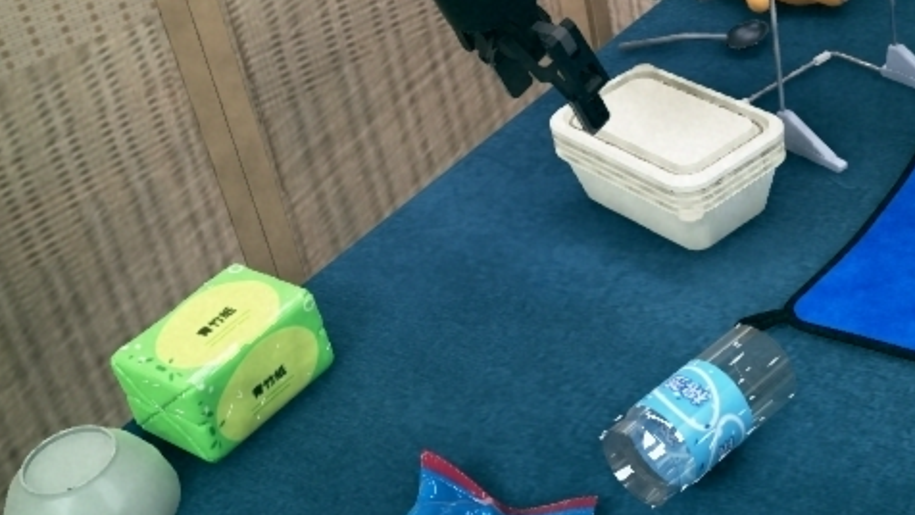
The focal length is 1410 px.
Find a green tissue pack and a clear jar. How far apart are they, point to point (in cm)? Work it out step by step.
Green tissue pack: pixel (181, 398), depth ~ 94.9 cm
Clear jar: pixel (704, 396), depth ~ 87.9 cm
Difference across the image ~ 34.8 cm
Depth difference = 94.9 - 87.9 = 7.0 cm
Distance = sqrt(difference across the image**2 + depth difference**2) = sqrt(34.8**2 + 7.0**2) = 35.5 cm
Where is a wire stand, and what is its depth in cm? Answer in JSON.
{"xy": [798, 133], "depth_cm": 119.0}
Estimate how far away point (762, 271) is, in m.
1.072
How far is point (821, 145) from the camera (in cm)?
118.2
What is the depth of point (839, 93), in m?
1.279
